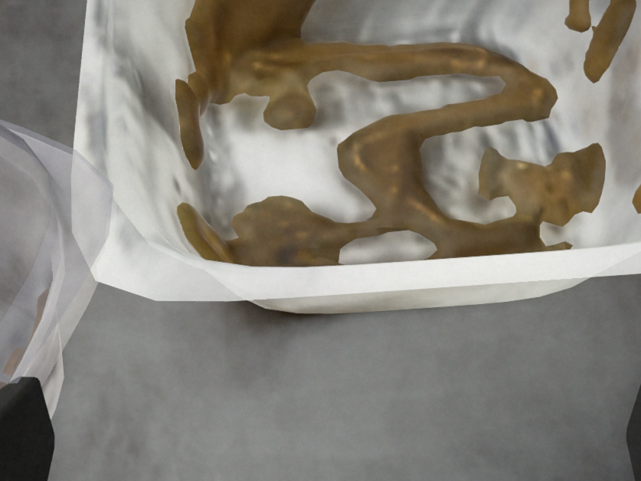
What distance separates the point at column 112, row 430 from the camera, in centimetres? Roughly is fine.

about 16 cm

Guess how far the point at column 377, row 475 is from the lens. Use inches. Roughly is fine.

about 6 in

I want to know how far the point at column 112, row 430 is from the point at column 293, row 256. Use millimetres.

about 54 mm

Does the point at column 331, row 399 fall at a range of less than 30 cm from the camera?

yes

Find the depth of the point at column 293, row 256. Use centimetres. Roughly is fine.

about 18 cm

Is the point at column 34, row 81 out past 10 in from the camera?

no

